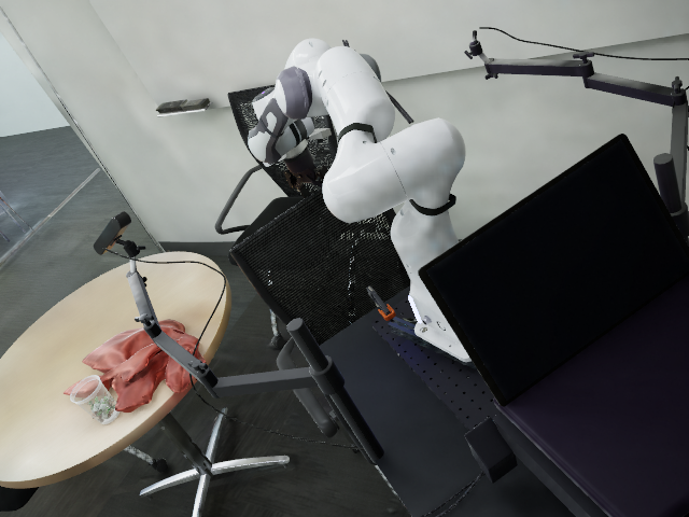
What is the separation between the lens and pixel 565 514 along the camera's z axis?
1.09 metres

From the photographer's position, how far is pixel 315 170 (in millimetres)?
2029

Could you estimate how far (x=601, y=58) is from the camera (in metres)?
2.21

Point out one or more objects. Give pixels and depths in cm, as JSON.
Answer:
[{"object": "cup", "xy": [92, 402], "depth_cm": 198.1}]

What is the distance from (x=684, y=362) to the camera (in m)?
1.00

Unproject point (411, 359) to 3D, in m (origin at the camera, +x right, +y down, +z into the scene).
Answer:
(0.130, 0.195, 1.454)

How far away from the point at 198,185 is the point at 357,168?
8.238ft

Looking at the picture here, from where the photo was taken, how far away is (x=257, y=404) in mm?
2983

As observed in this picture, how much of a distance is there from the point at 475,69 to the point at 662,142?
623 millimetres

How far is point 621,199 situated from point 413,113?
1662mm

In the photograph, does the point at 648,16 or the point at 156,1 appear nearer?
the point at 648,16

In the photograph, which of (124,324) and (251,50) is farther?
(251,50)

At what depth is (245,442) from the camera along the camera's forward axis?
2851mm

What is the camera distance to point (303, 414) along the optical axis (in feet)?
9.30

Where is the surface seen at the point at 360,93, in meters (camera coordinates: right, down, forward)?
(0.027, -0.289, 1.313)

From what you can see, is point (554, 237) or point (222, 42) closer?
point (554, 237)

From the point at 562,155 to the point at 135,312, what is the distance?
1.50 metres

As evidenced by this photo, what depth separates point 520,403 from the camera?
106.4cm
